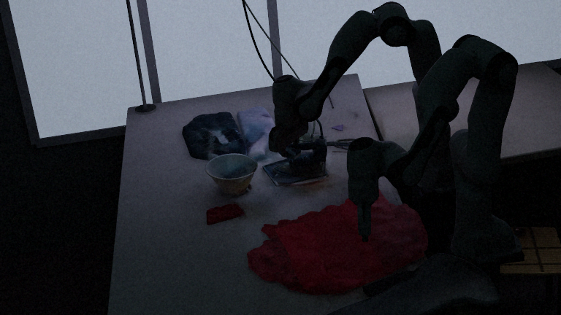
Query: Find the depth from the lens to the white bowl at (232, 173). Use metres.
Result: 3.38
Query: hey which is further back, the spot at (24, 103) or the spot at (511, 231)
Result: spot at (24, 103)
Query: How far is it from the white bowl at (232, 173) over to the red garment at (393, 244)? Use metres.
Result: 0.77
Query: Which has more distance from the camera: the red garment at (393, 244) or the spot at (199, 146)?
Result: spot at (199, 146)
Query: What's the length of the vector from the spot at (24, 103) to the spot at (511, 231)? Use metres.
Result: 2.38
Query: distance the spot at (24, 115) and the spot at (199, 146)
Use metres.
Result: 1.00
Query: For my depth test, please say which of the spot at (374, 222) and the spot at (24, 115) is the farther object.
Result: spot at (24, 115)
